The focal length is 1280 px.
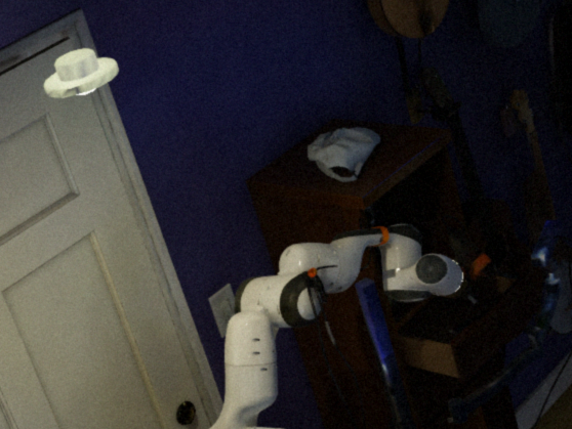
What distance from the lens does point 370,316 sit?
8.110ft

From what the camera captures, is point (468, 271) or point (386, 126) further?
point (386, 126)

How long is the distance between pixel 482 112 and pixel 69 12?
5.391 feet

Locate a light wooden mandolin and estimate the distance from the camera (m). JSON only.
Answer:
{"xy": [407, 1], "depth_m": 3.555}

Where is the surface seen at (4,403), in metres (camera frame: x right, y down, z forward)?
(-0.638, 0.430, 2.898)

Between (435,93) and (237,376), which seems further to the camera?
(435,93)

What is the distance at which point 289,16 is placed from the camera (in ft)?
11.169

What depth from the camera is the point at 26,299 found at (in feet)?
9.587

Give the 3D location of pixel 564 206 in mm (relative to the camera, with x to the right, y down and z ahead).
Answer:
(985, -29, 4510)

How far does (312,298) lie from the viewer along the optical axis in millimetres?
2639

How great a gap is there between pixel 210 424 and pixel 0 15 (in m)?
1.234

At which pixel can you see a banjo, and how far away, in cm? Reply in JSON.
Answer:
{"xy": [531, 185], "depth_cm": 412.8}

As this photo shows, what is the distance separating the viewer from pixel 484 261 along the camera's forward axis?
3036mm

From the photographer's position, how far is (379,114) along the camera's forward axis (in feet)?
12.207

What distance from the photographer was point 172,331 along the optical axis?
3237 millimetres

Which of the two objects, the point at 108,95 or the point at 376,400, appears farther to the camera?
the point at 376,400

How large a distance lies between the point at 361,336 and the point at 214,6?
929 millimetres

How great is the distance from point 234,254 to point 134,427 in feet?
1.699

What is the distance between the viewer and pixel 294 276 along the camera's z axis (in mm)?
2704
